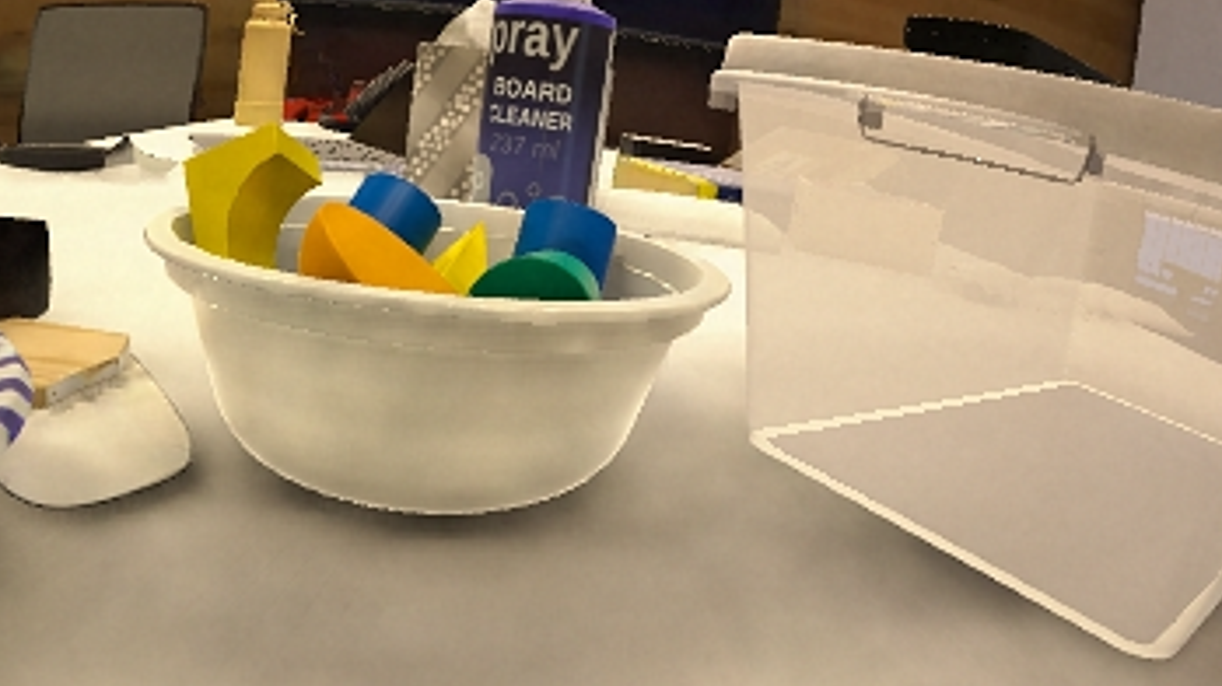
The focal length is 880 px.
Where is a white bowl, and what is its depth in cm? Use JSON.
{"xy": [509, 407], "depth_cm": 18.1}
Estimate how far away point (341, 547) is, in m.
0.18
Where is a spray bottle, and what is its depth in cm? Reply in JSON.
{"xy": [568, 33], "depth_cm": 32.4}
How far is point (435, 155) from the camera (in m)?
0.60
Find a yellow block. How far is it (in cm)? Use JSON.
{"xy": [243, 176], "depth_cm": 21.4}
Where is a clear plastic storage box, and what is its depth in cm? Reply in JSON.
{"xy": [929, 271], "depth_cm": 20.5}
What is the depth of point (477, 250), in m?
0.27
